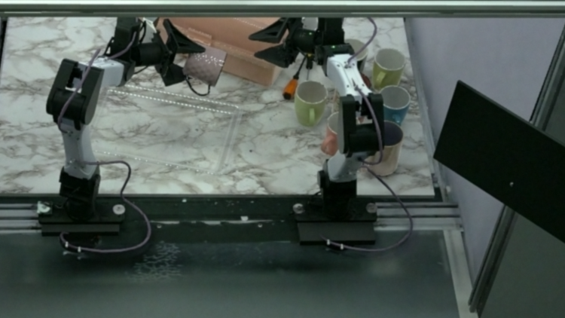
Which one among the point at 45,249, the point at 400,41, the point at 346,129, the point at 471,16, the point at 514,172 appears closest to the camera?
the point at 471,16

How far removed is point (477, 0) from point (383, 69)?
1049mm

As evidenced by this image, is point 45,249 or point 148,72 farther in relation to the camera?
point 148,72

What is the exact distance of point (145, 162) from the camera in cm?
291.8

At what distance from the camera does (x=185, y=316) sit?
2.64 metres

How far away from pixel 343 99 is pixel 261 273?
49.9cm

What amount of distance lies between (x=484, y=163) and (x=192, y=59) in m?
0.86

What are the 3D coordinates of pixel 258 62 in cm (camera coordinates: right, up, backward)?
(-6.3, 25.1, -303.5)

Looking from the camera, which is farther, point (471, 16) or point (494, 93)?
point (494, 93)

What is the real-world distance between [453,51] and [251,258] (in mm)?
728

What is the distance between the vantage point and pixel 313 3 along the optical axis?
1938 mm

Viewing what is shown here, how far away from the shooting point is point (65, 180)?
8.792ft

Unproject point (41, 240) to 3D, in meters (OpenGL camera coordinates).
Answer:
(-0.565, -0.190, -2.743)

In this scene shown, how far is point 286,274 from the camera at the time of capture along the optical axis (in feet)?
8.97

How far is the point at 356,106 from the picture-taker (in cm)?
248.4

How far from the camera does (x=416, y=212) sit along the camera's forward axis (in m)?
2.89

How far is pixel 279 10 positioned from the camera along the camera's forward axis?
6.395ft
